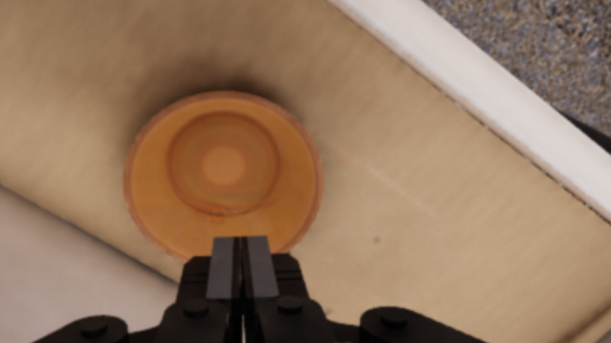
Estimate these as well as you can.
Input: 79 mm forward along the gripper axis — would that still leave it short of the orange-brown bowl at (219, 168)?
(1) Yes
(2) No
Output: (1) Yes
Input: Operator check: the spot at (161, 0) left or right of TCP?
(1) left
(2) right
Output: (1) left
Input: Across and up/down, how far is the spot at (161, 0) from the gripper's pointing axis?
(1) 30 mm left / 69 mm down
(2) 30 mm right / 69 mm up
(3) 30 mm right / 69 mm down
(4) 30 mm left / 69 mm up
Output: (4) 30 mm left / 69 mm up
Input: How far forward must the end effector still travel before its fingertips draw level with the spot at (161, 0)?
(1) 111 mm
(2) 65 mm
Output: (1) 111 mm
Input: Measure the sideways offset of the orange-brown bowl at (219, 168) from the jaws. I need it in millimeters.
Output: 8 mm left
